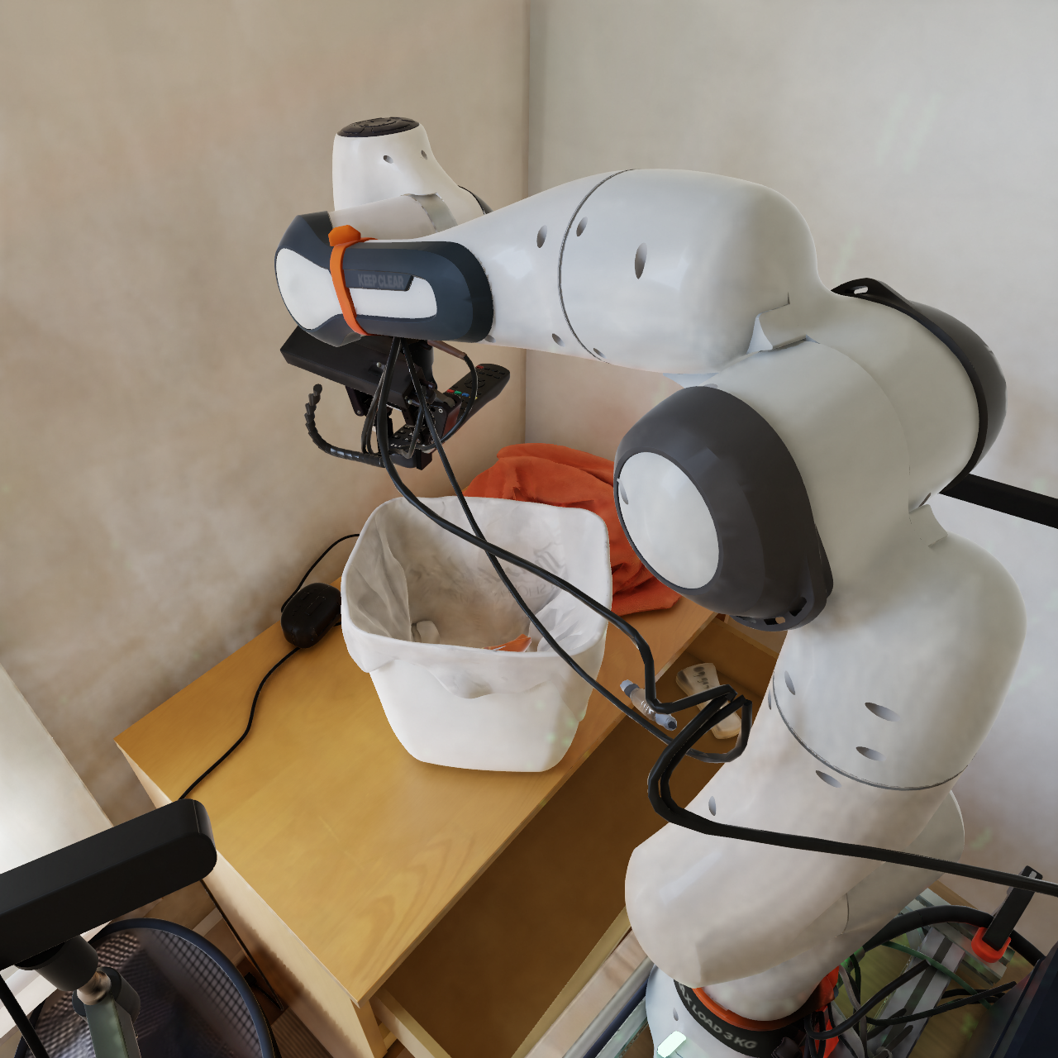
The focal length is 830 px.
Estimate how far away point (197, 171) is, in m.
0.846
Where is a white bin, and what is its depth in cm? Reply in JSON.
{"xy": [426, 712], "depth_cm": 89.3}
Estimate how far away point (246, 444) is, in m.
1.058
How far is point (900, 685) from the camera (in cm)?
38.0
